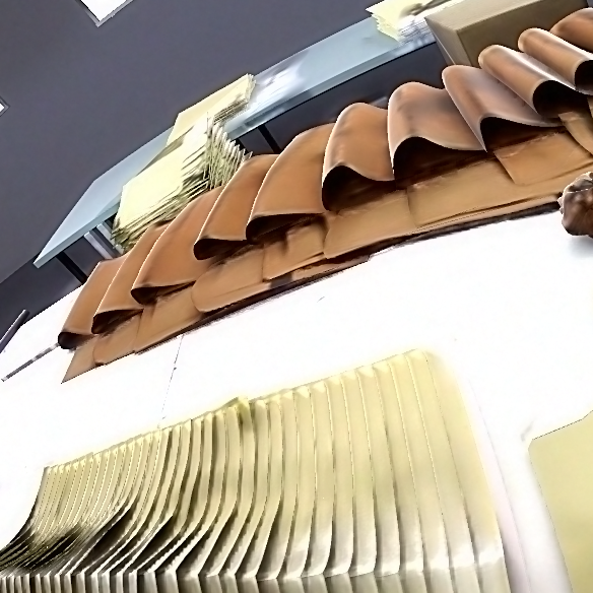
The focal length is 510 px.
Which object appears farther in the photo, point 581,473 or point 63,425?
point 63,425

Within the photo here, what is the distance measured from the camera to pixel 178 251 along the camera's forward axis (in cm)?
97.8

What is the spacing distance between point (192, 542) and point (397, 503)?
192 millimetres

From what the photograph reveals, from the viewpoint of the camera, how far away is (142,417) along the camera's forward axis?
684 millimetres

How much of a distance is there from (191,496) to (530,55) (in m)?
0.965

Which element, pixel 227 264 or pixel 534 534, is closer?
pixel 534 534

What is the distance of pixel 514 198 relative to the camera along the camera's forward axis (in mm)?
624

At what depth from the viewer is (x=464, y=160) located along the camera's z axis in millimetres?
749

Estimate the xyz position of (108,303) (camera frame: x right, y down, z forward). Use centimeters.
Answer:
(-37.0, 0.6, 95.7)

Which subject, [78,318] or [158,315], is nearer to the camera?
[158,315]

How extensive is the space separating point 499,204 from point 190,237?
607 mm

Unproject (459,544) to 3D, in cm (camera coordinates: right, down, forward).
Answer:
(13.0, 17.7, 33.7)

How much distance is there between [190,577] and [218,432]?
206mm

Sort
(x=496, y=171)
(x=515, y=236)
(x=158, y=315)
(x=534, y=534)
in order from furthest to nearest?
(x=158, y=315)
(x=496, y=171)
(x=515, y=236)
(x=534, y=534)

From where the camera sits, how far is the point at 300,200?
0.845 m

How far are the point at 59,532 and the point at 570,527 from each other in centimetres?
58.4

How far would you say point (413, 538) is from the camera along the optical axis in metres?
0.359

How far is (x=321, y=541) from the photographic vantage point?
0.381 metres

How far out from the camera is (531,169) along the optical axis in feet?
2.133

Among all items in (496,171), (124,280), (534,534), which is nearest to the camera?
(534,534)

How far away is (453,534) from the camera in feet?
1.140

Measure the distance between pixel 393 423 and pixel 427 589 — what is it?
0.170 m

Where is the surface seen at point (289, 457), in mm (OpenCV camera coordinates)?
(-5, 159, 487)
